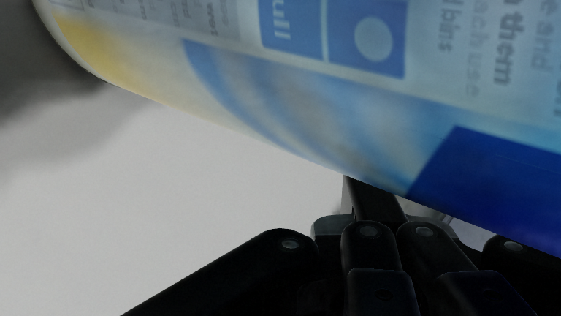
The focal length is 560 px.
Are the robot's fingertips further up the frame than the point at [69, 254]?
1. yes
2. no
1. yes
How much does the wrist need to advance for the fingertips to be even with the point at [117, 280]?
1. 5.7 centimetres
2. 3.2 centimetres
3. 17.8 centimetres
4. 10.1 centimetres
1. 5.7 centimetres
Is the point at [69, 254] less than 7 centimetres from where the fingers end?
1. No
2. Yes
1. No
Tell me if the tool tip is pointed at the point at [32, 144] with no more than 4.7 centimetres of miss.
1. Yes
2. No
2. No
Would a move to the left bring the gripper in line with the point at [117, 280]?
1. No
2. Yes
2. Yes
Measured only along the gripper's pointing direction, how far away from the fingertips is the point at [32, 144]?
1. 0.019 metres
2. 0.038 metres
2. 0.038 metres
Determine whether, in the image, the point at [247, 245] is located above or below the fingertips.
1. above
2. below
2. below
